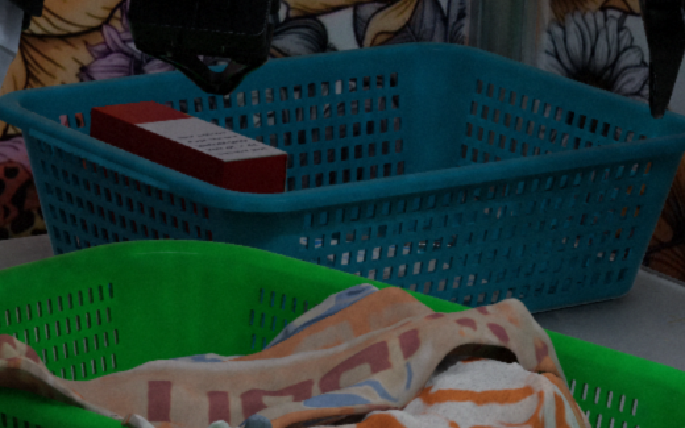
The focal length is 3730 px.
Operator: Does the teal basket at x=430, y=67 sit beyond the 1.2 m mark from the camera?
Robot: yes
Operator: Along the viewing direction, how far away is the point at x=315, y=369, in m? Just the number.
Robot: 1.7
Operator: Kindly provide the distance between the point at x=73, y=206 and the teal basket at x=430, y=67. Report lengths in m. Just the number.
Robot: 0.3
